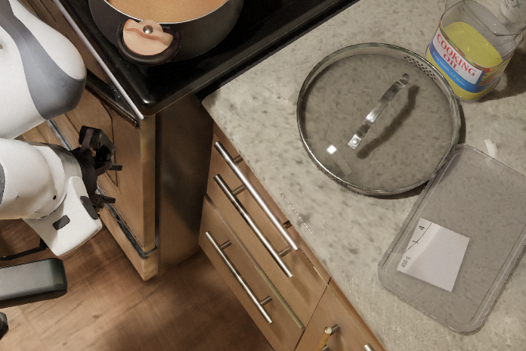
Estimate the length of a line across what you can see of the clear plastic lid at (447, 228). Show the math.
Real span ≈ 15.4 cm
Edge pixels: (411, 207), (513, 268)
Span in the image = √((513 - 411)² + (268 - 207)²) = 119 px
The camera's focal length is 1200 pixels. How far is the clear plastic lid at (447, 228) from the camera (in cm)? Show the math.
Depth = focal length · real span / span in the image = 1200 · 15.4 / 119 = 155.3 cm
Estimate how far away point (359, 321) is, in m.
1.74
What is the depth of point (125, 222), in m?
2.29
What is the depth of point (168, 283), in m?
2.51
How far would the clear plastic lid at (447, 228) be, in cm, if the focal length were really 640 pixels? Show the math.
Depth = focal length · real span / span in the image = 640 · 15.4 / 119 = 82.8 cm
